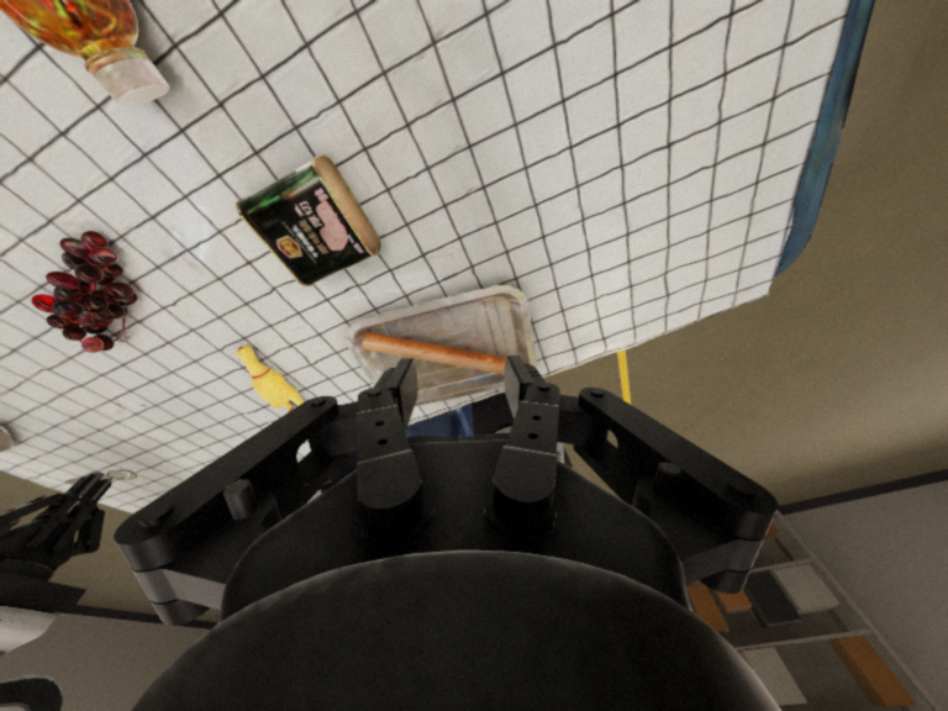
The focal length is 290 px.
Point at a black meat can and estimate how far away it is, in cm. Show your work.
Location: (291, 221)
Endpoints: (269, 249), (356, 200)
Apparent span = sqrt((356 - 269)^2 + (249 - 200)^2) = 100 px
True span: about 10.0 cm
Depth = focal length * true span / apparent span = 290 * 10.0 / 100 = 29.0 cm
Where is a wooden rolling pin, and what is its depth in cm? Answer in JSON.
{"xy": [391, 345], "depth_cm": 40.3}
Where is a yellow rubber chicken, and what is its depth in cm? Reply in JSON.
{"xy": [268, 380], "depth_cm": 43.5}
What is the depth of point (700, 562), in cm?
6.0
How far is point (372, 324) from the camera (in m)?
0.39
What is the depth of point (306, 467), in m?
0.10
